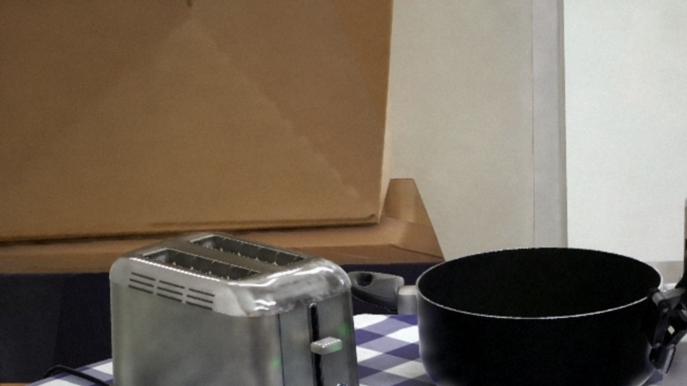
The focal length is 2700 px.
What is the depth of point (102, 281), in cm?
314.5
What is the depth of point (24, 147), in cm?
318.8
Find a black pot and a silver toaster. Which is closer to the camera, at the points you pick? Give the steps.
Black pot: at (565, 300), depth: about 279.3 cm
Silver toaster: at (277, 355), depth: about 240.7 cm
Compare the depths: 240.7 < 279.3
Closer to the camera: silver toaster
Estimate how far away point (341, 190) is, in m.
3.219
